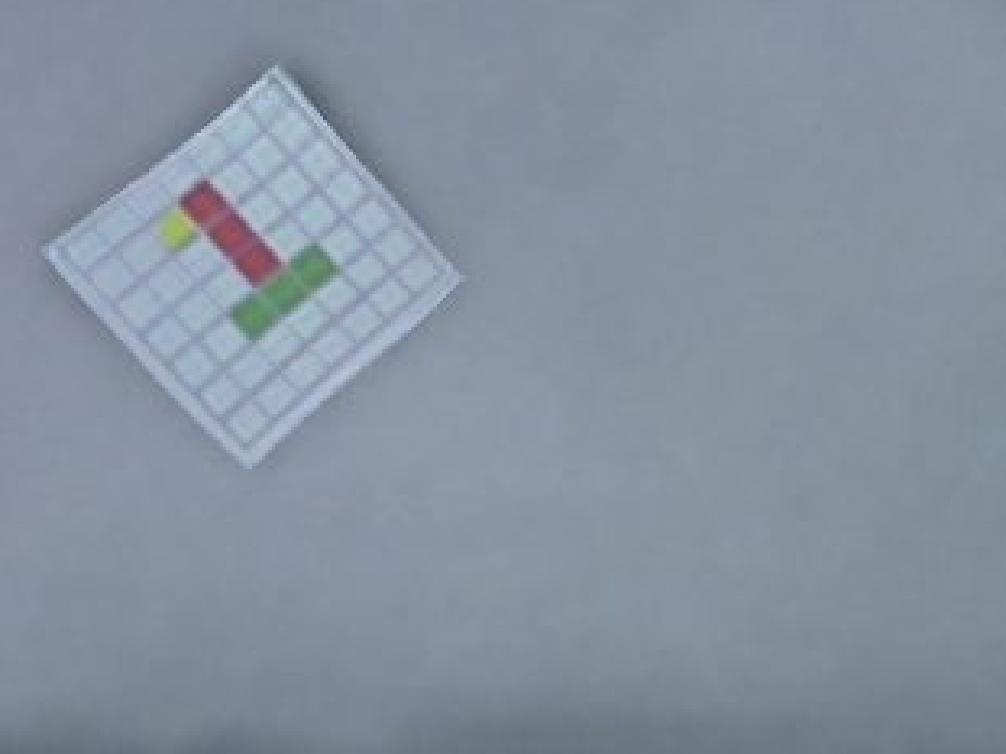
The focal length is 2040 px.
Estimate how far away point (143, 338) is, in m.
0.453
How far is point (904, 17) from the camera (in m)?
0.487
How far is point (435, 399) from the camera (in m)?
0.460
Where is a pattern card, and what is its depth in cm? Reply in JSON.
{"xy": [240, 325], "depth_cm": 45.6}
